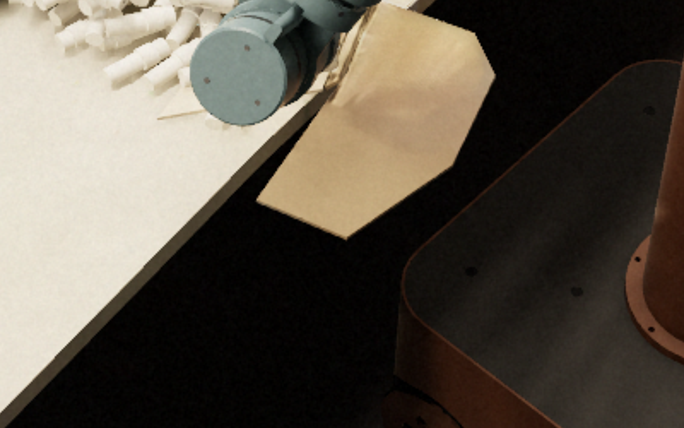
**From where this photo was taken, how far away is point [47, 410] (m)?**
Roughly 3.15 m.

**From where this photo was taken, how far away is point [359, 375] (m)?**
Roughly 3.19 m.

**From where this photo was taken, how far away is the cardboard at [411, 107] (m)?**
Roughly 2.46 m.

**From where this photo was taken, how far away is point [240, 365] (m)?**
Roughly 3.20 m.

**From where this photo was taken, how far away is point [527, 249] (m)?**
Roughly 2.95 m.

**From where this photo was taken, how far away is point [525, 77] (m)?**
Roughly 3.47 m.

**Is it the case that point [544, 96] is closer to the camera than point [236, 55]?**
no

